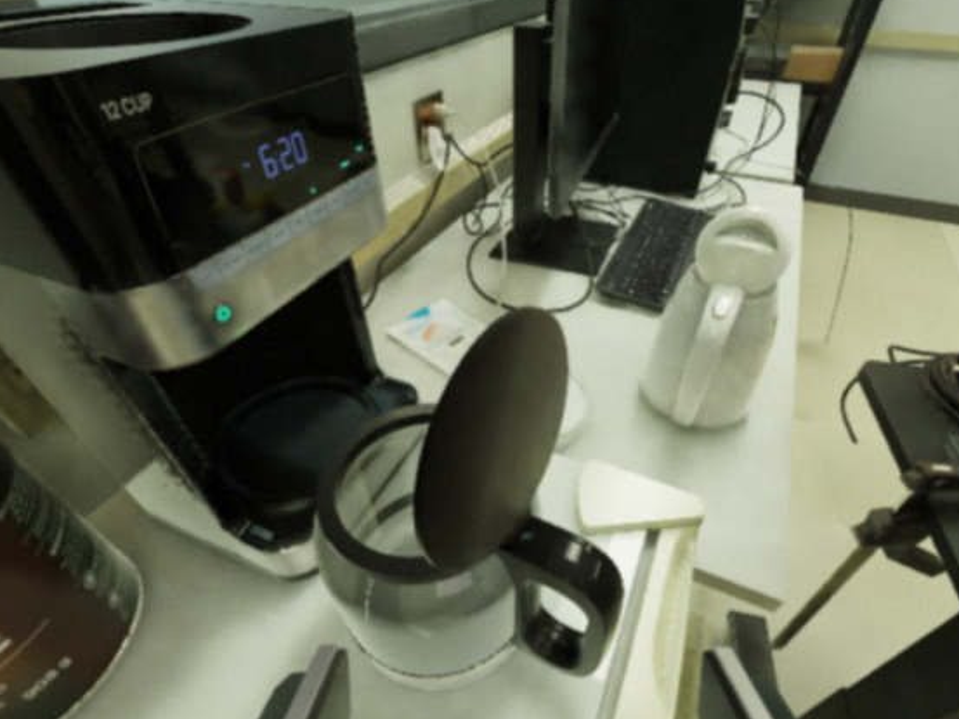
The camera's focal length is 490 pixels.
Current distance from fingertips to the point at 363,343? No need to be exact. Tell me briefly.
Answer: Around 38 cm, I'd say.
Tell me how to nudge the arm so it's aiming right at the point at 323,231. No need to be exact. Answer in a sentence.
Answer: Shift 12 cm to the left and 13 cm up.
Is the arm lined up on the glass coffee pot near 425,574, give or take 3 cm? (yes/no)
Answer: no
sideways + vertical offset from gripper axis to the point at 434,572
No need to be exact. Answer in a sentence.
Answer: The sideways and vertical offset from the gripper's axis to the point at 434,572 is 4 cm to the left and 4 cm down.
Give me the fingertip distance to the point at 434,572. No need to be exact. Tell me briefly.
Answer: 12 cm, roughly.
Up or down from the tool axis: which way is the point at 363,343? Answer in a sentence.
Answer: For pointing at the point at 363,343, the required vertical shift in gripper coordinates is up.
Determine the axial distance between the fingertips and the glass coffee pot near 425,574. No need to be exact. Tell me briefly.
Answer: The glass coffee pot near 425,574: 10 cm.
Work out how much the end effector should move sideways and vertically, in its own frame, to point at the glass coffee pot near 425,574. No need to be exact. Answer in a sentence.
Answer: To center the glass coffee pot near 425,574 on the tool axis, the gripper moves 5 cm to the left and 4 cm down.
